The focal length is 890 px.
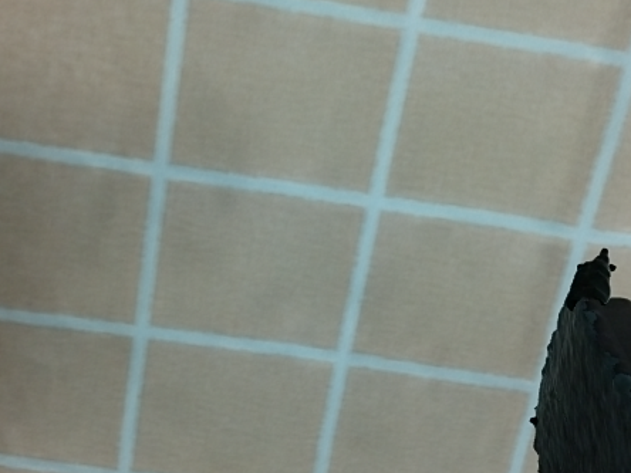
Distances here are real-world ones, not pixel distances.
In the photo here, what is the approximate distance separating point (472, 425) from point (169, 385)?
7.4 centimetres

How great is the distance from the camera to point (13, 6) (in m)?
0.179

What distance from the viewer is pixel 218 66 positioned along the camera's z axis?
18.5cm

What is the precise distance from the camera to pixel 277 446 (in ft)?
0.712

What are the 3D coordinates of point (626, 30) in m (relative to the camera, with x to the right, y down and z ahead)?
(0.064, -0.043, 0.186)

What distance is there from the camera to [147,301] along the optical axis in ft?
0.668

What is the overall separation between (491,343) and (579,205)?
0.124ft

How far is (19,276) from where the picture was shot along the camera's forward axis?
200 millimetres

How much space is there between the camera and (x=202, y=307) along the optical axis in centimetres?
20.5

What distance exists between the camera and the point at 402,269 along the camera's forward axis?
8.01 inches

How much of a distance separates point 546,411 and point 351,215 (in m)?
0.103

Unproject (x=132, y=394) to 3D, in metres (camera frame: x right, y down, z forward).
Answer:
(-0.044, 0.038, 0.211)

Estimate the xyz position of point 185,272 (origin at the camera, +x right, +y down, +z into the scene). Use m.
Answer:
(-0.030, 0.008, 0.201)

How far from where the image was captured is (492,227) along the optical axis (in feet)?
0.658

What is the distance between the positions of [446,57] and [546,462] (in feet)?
0.349

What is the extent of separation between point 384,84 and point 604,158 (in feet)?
0.168

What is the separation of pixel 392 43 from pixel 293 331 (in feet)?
0.229

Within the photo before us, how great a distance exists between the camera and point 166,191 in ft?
0.638
